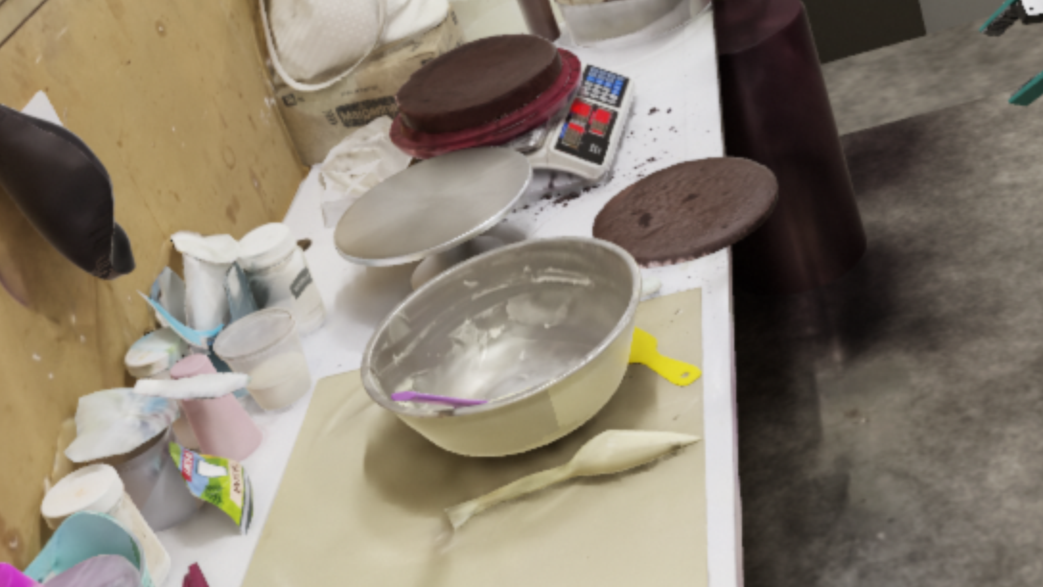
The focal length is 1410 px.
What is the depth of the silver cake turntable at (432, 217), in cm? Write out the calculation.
Actual span ≈ 28.9 cm
Opposite edges: (347, 260), (530, 168)
Span in pixels = √((530 − 347)² + (260 − 168)²) = 205 px
Depth = focal length × actual span / span in pixels = 1410 × 28.9 / 205 = 198.8 cm
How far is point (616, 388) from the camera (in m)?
1.618
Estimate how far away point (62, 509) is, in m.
1.575
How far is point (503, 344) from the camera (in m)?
1.804
